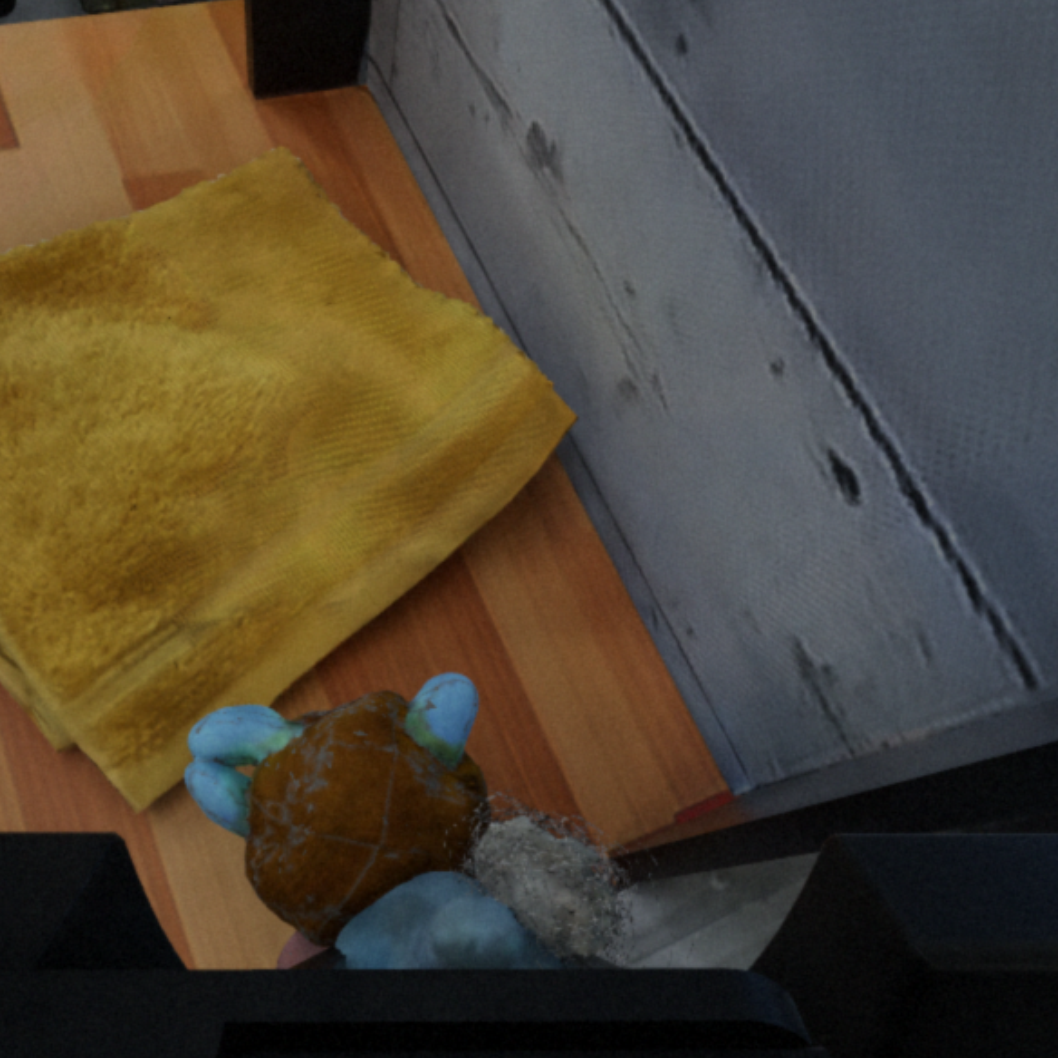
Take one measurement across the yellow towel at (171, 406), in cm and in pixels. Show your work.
True size ≈ 16.5 cm
Edge pixels: (36, 244), (357, 630)
Size in the image = √((357 - 36)² + (630 - 244)²) = 502 px
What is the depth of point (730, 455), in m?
0.208
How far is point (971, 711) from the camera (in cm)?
16.6
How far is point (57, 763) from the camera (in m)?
0.231
